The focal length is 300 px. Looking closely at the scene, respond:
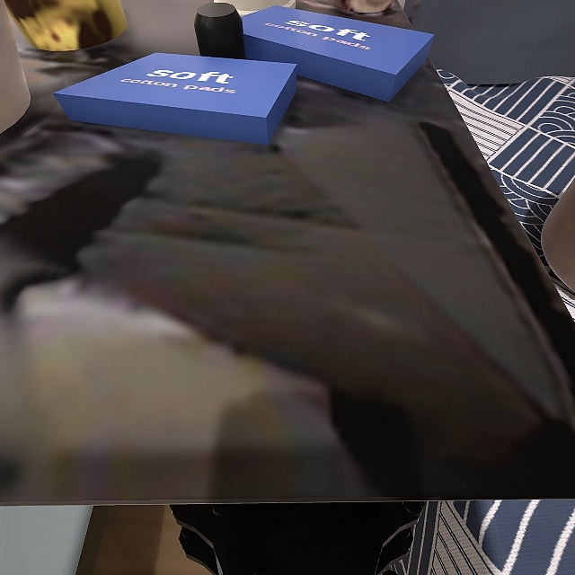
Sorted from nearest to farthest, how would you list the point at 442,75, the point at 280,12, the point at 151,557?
the point at 280,12 < the point at 442,75 < the point at 151,557

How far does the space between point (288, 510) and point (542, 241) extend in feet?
0.680

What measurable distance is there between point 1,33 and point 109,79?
4.1cm

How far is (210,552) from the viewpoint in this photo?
0.368 feet

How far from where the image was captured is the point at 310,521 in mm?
102

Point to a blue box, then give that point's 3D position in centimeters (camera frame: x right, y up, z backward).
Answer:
[307, 40], at (1.1, 13.6, -16.8)

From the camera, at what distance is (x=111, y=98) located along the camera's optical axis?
0.139m

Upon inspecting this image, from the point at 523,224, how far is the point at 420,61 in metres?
0.125

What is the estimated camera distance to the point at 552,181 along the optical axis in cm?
22.9

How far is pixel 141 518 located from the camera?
726 millimetres

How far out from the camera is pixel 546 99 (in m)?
0.278

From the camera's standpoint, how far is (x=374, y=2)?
215 mm

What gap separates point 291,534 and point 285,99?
0.591 ft

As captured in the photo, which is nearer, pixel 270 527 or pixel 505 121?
pixel 270 527

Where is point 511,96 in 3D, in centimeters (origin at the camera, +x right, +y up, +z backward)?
(21.0, 17.9, -28.5)

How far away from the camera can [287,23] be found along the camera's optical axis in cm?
18.0

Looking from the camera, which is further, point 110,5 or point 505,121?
point 505,121

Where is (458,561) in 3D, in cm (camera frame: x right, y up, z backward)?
(7.7, -12.4, -13.7)
